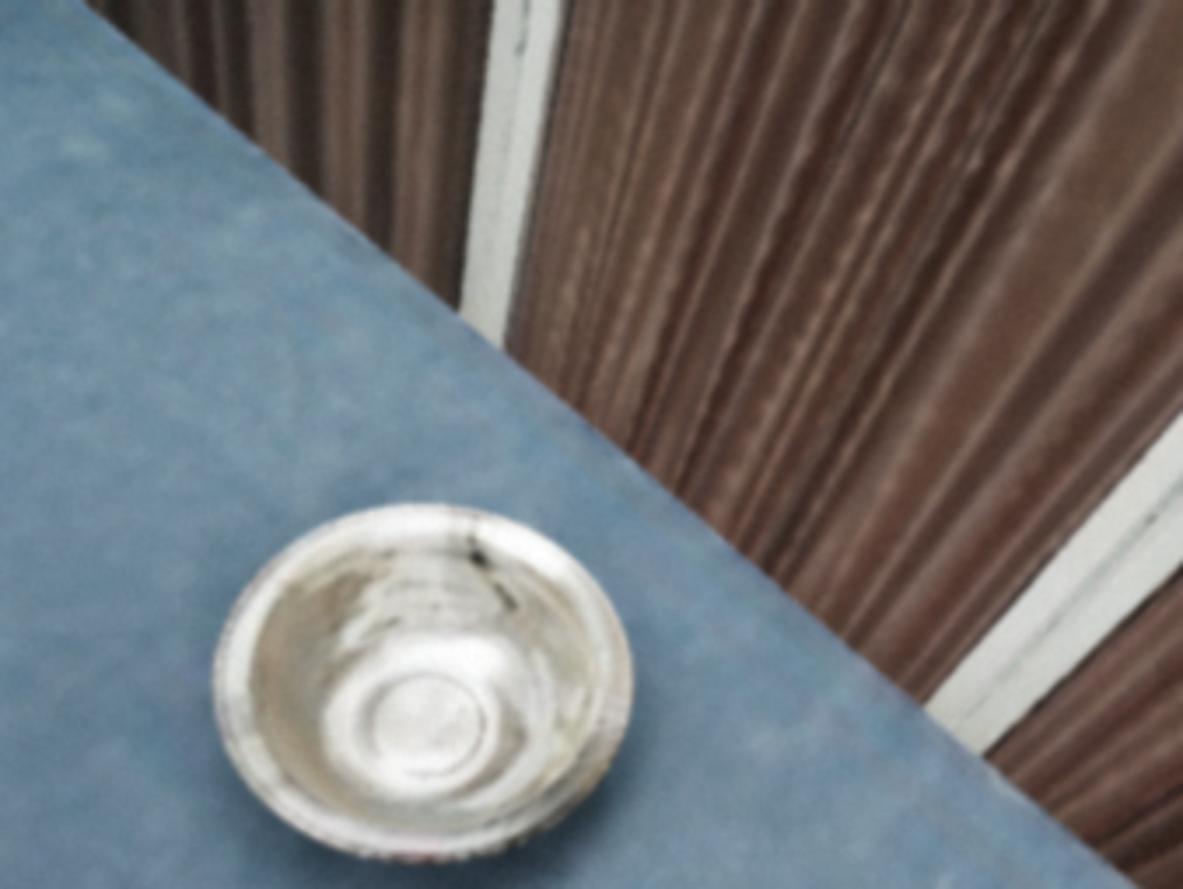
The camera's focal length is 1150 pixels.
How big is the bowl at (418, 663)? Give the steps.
Real size ≈ 13.6 cm
Edge pixels: (213, 684), (632, 684)
Apparent size = 632 - 213 = 419 px
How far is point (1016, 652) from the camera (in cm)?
85.8
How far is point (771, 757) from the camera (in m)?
0.453
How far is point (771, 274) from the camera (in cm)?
82.9
